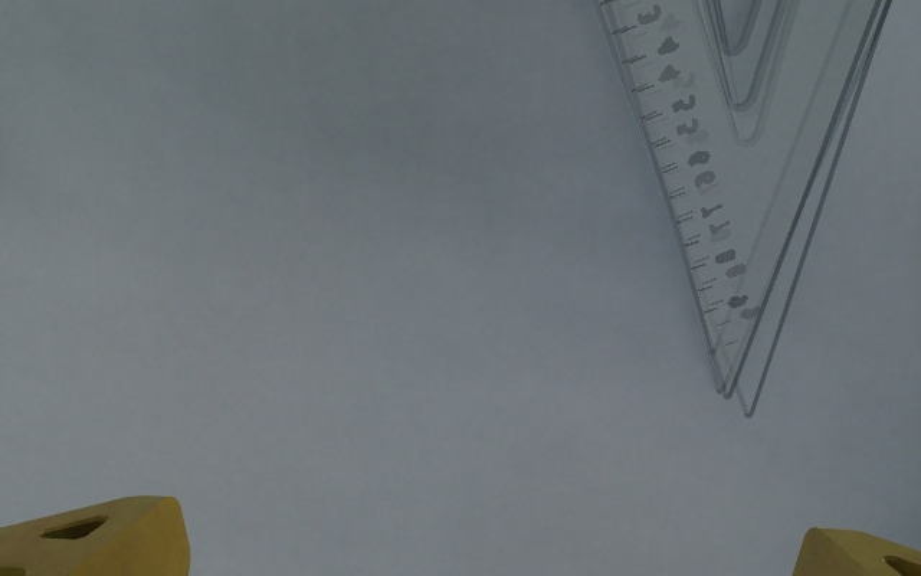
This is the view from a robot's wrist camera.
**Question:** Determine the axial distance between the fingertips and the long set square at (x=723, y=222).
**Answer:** 5.2 centimetres.

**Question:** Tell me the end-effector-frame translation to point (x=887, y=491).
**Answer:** Using the gripper's own axes, the move from the fingertips to point (x=887, y=491) is 9.3 centimetres to the right, 4.4 centimetres down and 6.1 centimetres forward.

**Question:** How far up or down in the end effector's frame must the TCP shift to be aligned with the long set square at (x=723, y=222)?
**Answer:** The gripper should go 2.5 centimetres up.

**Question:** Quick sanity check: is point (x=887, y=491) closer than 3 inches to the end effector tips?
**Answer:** Nope.

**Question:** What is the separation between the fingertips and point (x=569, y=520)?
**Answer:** Around 8.5 centimetres to point (x=569, y=520).

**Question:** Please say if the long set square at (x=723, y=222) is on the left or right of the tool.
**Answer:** The answer is right.

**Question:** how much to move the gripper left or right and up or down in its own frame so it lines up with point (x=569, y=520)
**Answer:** Go 2.1 centimetres to the right and 5.7 centimetres down.

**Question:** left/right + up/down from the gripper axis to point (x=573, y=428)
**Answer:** To line the gripper up with point (x=573, y=428) in its own frame, it should move 2.0 centimetres to the right and 2.9 centimetres down.

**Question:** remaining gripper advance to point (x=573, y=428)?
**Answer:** That'd be 6.0 centimetres.

